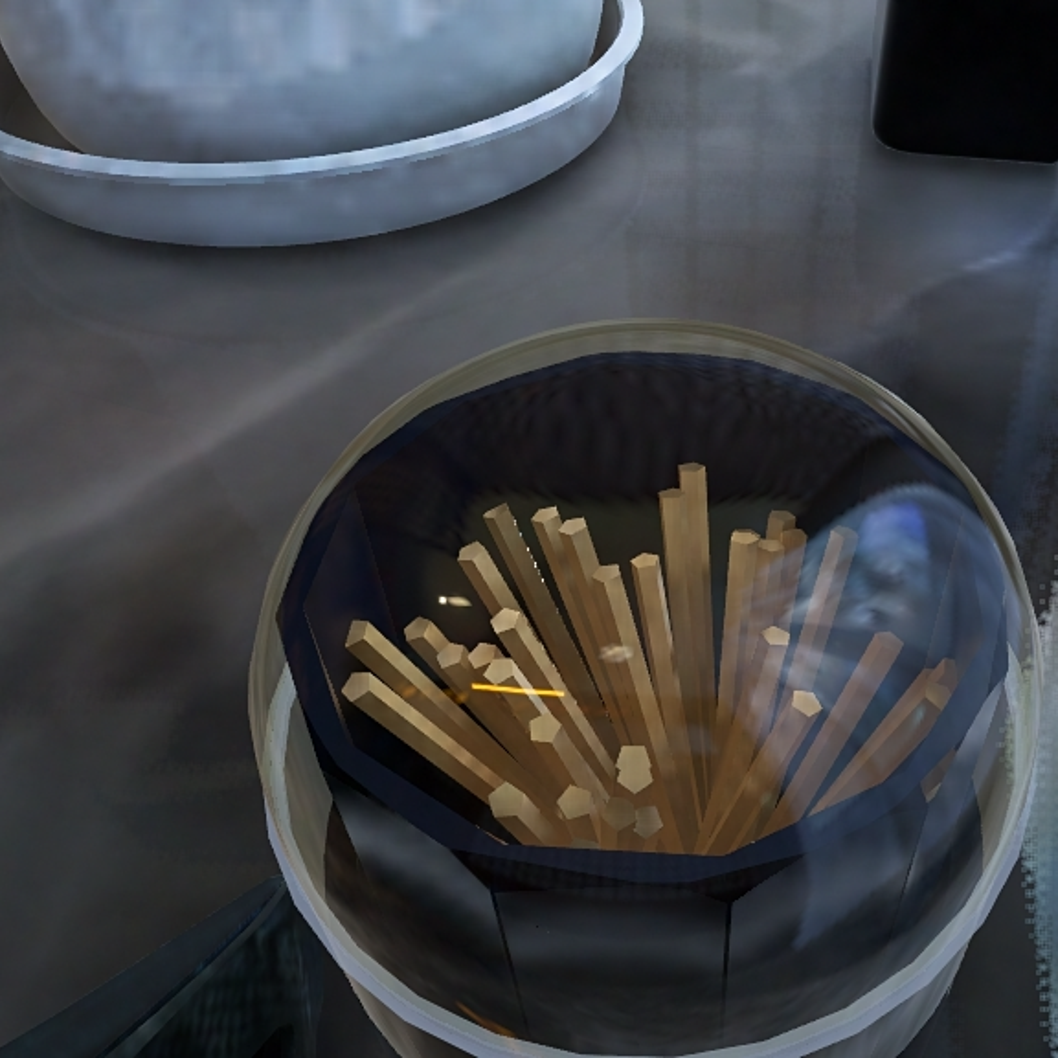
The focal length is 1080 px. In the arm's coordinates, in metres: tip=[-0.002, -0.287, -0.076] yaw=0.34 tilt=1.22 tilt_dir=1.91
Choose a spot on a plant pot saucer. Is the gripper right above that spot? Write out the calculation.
Plant pot saucer: pixel (313, 195)
Where the gripper would land: (682, 1015)
Error right in the image ≈ -0.076 m
Error up in the image ≈ 0.149 m
Image right, in the arm's axes = (cos(yaw), sin(yaw)) = (cos(0.34), sin(0.34)) = (0.943, 0.333)
Image up, in the arm's axes = (-sin(yaw), cos(yaw)) = (-0.333, 0.943)
Move = error right × image right + error up × image up = -0.076 × (0.943, 0.333) + 0.149 × (-0.333, 0.943) = (-0.121, 0.115) m
New position = tip + move = (-0.002, -0.287) + (-0.121, 0.115) = (-0.123, -0.172) m
Distance to move = √((-0.121)² + 0.115²) = 0.167 m
Lined up (within 0.02 m)? 0.167 ≥ 0.02, so no
